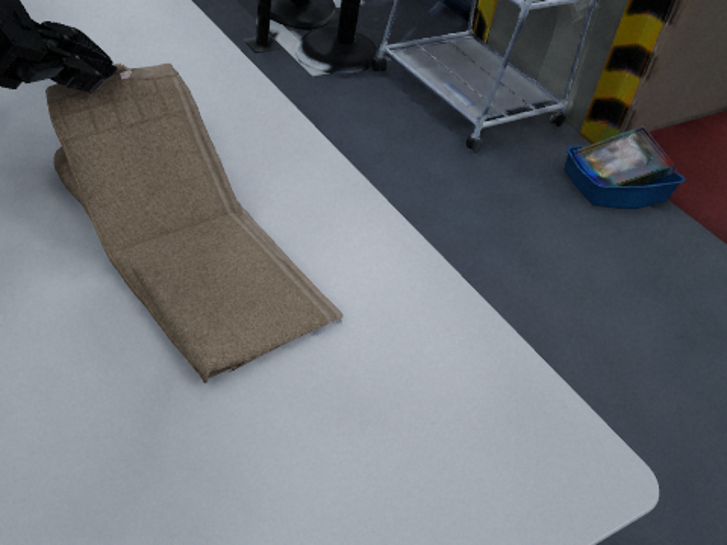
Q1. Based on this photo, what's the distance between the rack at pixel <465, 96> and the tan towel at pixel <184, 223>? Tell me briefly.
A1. About 6.4 ft, straight-line.

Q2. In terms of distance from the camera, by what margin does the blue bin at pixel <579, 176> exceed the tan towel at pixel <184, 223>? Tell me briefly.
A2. Estimated 5.3 ft.

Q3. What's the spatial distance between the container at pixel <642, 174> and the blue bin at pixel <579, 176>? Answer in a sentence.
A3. The distance is about 0.6 ft.

